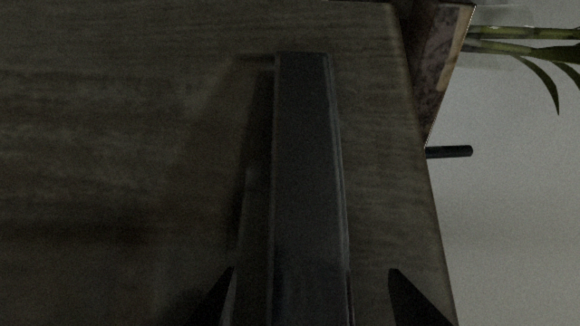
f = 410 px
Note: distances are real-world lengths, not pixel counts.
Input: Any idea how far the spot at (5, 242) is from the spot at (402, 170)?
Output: 135 millimetres
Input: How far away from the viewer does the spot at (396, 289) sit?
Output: 102 millimetres
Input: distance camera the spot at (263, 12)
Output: 188 millimetres
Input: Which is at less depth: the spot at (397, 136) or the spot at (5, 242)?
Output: the spot at (5, 242)
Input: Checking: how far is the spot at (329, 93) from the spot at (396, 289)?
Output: 71 millimetres
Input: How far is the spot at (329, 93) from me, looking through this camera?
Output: 144 millimetres
